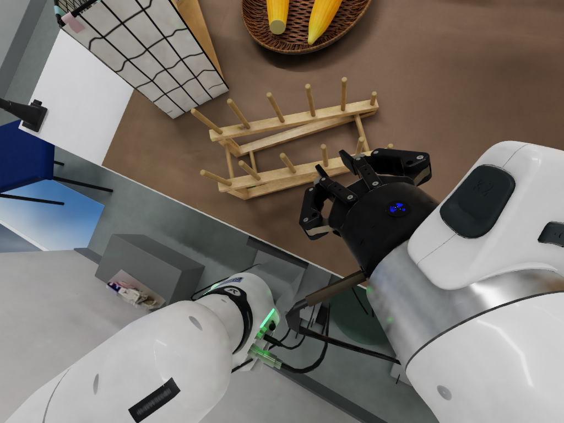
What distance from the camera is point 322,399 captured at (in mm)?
995

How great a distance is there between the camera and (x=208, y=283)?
127.4cm

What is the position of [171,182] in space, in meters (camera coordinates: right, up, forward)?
(-0.255, 0.068, 0.512)

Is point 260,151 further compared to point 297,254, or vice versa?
point 260,151

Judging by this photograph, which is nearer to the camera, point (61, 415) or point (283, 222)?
point (61, 415)

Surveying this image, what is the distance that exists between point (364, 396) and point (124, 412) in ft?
4.032

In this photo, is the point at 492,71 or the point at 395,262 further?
the point at 492,71

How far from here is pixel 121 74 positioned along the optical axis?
0.404 meters

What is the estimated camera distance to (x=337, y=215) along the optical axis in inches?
8.18

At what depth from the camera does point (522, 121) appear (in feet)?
1.201

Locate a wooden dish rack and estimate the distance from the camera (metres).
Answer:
(237, 185), 0.374 metres

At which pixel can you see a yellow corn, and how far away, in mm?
[325,12], 420 mm

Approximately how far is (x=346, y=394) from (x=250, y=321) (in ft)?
3.211

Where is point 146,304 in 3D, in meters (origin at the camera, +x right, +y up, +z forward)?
(-0.629, -0.430, 1.027)

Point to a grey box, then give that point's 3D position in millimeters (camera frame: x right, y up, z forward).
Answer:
(153,270), at (-653, -301, 1126)

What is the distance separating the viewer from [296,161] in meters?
0.448

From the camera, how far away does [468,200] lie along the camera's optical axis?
0.102 m

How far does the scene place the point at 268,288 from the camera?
1.732ft

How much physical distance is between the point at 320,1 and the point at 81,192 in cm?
192.3

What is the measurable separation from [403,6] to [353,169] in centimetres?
42.0
